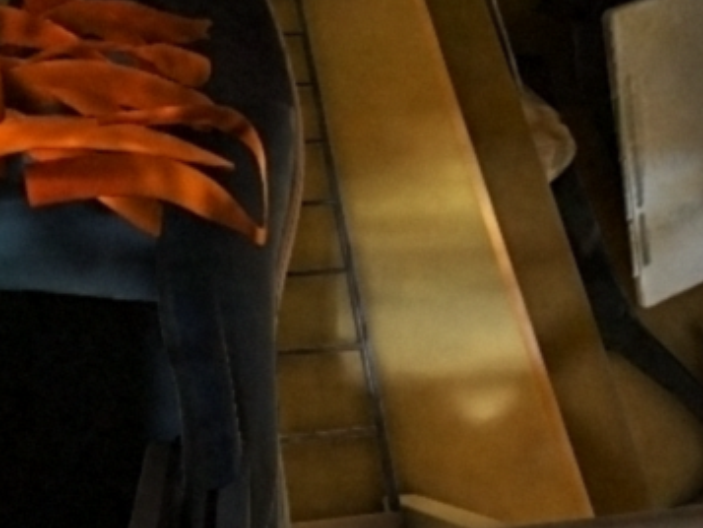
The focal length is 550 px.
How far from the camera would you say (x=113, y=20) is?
123 mm

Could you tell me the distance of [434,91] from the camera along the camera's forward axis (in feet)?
0.980

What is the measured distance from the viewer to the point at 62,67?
0.306 feet

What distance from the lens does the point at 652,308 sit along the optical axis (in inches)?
25.87

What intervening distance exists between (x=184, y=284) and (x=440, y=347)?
0.186 m

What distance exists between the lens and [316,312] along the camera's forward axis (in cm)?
25.0

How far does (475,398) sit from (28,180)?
0.705 ft

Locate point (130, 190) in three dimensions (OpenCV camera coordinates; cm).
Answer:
(-3.7, -1.2, 8.6)

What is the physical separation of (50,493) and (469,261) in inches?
7.82

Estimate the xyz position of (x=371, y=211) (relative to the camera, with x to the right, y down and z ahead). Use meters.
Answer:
(0.007, -0.026, 0.270)

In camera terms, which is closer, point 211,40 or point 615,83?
point 211,40

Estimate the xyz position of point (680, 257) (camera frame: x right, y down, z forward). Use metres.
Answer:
(0.316, -0.013, 0.620)

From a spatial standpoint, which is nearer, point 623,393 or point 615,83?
point 615,83

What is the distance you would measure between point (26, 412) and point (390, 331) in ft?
0.501

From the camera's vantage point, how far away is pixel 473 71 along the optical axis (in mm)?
413

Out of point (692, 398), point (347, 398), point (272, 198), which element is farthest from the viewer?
point (692, 398)

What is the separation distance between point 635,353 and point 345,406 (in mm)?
456

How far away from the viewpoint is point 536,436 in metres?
0.258

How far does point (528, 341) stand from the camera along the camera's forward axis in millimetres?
270

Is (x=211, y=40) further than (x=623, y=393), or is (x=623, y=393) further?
(x=623, y=393)

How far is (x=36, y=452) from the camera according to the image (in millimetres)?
147

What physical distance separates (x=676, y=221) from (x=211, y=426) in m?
0.612

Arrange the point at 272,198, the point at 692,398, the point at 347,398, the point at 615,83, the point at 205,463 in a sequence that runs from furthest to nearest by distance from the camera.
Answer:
the point at 692,398, the point at 615,83, the point at 347,398, the point at 272,198, the point at 205,463
